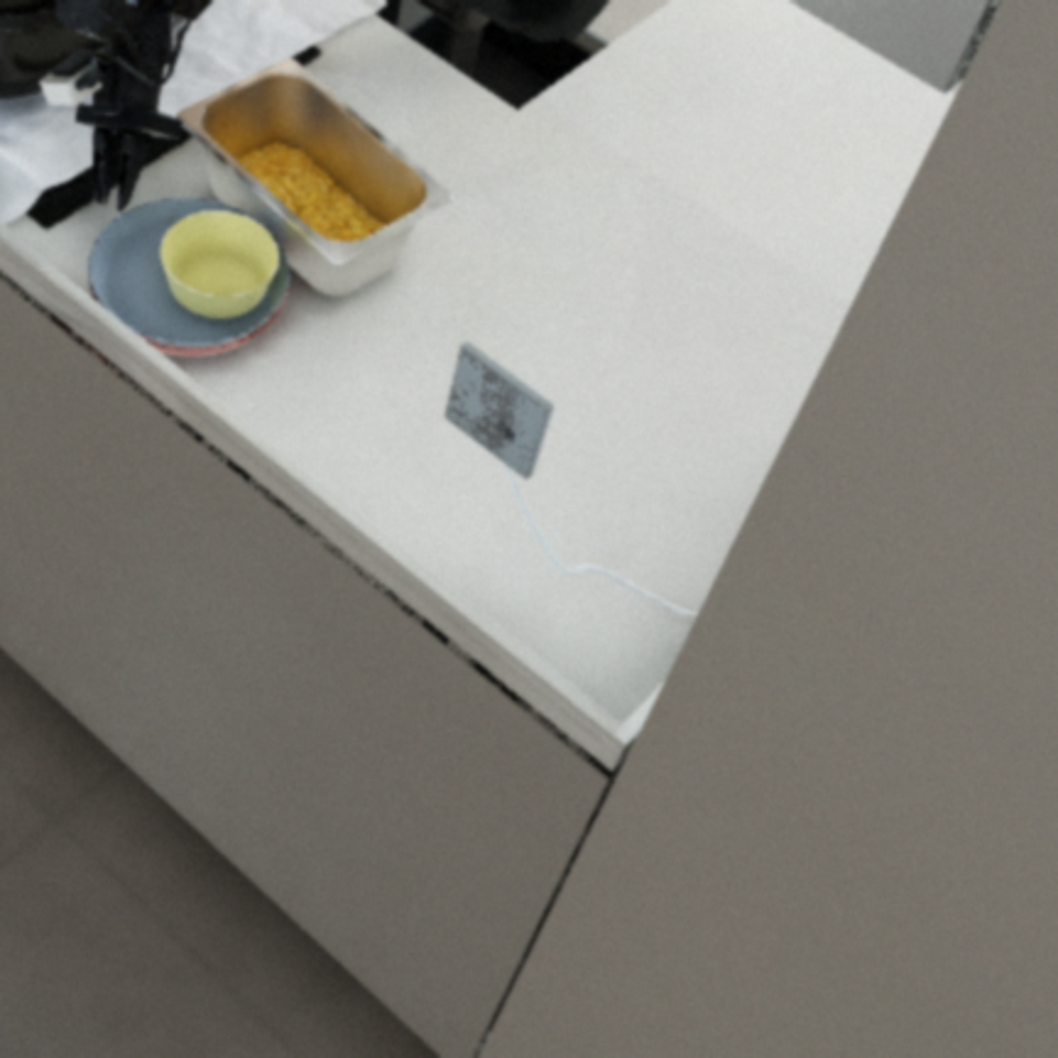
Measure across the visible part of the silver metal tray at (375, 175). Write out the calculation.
Real size: about 26.0 cm
Edge pixels: (213, 93), (401, 256)
Apparent size = sqrt((401 - 213)^2 + (256 - 93)^2) = 249 px
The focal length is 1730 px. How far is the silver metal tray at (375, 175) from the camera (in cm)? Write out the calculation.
Distance = focal length * real size / apparent size = 1730 * 26.0 / 249 = 180.6 cm
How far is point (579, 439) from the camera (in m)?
1.70
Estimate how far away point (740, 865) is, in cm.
142.8
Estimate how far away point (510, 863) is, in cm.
172.4
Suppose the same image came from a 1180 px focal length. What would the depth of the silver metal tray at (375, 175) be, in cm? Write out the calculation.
Distance = focal length * real size / apparent size = 1180 * 26.0 / 249 = 123.2 cm
